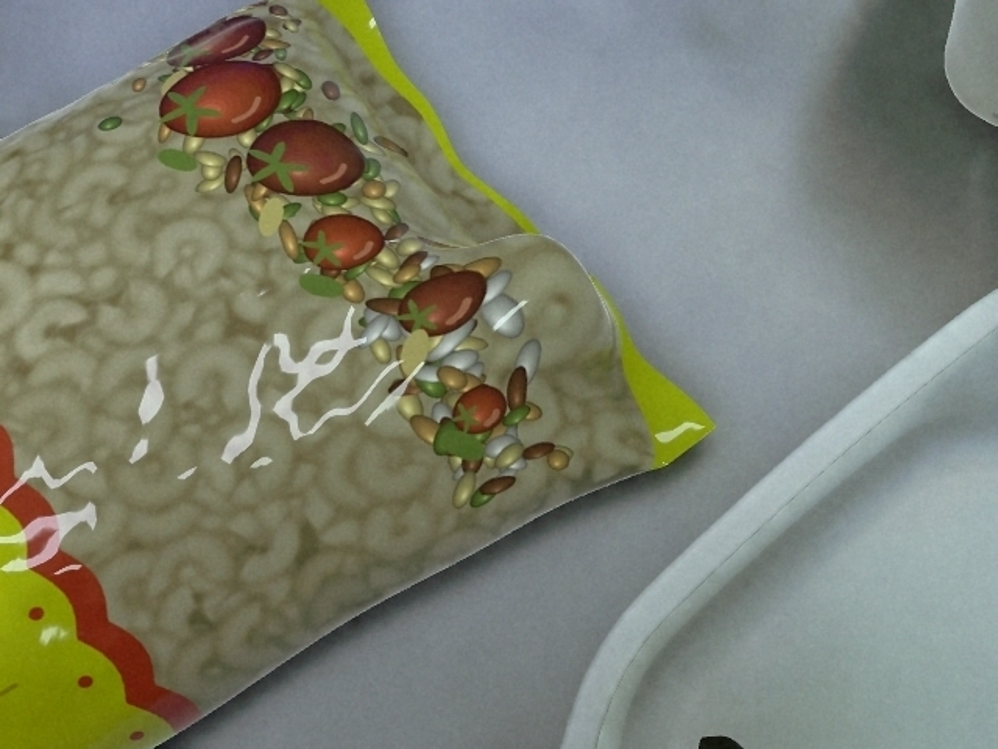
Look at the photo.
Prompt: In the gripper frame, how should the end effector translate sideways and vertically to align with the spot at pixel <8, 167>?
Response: 9.3 cm to the left, then 3.3 cm up.

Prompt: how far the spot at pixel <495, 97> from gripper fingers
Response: 19.1 cm.

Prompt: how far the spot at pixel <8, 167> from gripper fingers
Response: 16.8 cm.

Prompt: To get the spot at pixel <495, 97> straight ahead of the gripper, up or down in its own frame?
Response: Up.

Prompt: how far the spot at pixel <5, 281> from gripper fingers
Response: 14.3 cm.

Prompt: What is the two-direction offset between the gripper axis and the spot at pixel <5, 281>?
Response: 8.8 cm to the left, then 1.7 cm up.

